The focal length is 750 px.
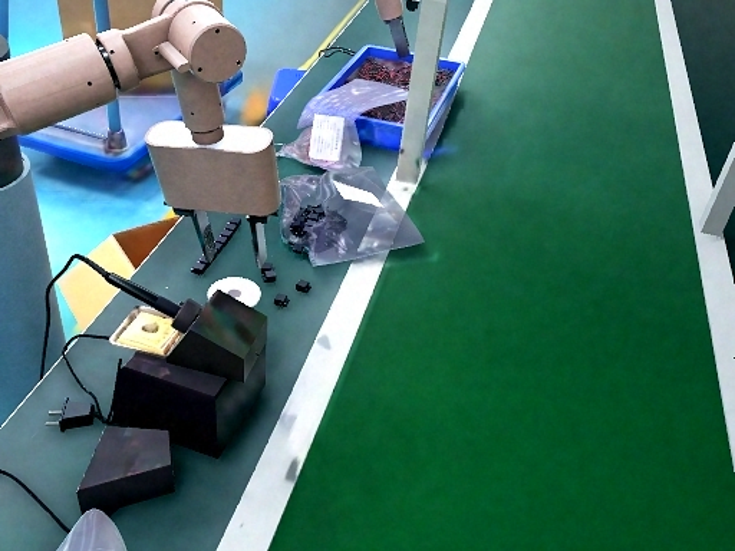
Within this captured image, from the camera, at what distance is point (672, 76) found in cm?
193.0

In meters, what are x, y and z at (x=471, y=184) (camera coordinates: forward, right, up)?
(1.408, 0.195, 0.171)

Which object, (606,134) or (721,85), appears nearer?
(606,134)

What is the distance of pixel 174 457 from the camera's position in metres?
0.859

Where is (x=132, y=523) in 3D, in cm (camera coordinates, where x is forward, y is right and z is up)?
(78.9, -24.7, -26.0)

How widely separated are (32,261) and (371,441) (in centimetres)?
72.5

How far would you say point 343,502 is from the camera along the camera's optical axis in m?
0.830

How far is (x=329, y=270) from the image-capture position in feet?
3.812

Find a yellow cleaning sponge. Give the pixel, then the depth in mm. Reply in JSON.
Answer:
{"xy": [152, 330], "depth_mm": 851}

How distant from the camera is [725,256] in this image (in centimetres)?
129.0

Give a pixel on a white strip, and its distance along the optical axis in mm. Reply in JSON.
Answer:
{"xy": [270, 482], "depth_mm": 837}

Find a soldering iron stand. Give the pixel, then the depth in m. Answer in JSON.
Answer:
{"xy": [214, 333], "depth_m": 0.797}

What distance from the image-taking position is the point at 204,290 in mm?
1096

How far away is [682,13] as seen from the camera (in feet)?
7.833

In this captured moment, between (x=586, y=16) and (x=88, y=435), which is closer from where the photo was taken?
(x=88, y=435)

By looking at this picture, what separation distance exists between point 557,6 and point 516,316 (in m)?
1.541

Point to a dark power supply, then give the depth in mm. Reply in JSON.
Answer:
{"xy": [148, 468], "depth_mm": 785}

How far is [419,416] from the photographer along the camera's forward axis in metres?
0.941

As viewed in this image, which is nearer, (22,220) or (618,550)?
(618,550)

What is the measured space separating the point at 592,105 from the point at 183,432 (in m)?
1.296

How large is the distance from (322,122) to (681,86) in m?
1.038
